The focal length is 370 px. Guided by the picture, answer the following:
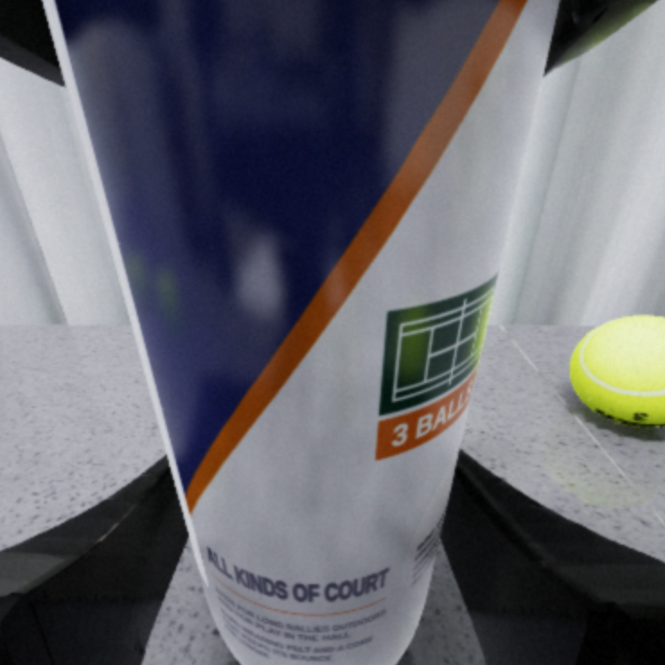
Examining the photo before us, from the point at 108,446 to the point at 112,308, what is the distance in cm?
22.9

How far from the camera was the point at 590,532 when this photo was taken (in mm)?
74

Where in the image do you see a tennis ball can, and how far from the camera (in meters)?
(302, 85), 0.036 meters

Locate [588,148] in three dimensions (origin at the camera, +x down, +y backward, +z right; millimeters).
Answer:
(-153, -343, 212)

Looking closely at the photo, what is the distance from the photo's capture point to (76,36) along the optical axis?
1.56 inches

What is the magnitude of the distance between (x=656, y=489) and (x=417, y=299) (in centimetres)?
23.0

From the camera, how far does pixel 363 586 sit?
0.241 ft

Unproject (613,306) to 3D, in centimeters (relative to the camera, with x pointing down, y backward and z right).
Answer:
(-2.3, -38.1, 26.3)

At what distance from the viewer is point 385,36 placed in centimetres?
3.6

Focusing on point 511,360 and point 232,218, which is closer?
point 232,218

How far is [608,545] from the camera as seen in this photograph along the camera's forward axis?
6.9cm

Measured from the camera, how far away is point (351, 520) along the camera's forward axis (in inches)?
2.50

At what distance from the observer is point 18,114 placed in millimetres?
307

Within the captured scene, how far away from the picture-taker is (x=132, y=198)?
0.045 meters

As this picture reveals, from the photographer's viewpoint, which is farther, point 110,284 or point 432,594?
point 110,284

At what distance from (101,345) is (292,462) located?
35.8 cm

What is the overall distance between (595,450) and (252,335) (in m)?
0.249

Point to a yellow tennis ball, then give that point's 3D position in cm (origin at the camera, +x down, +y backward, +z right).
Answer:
[638, 385], at (3.0, -21.5, 16.2)
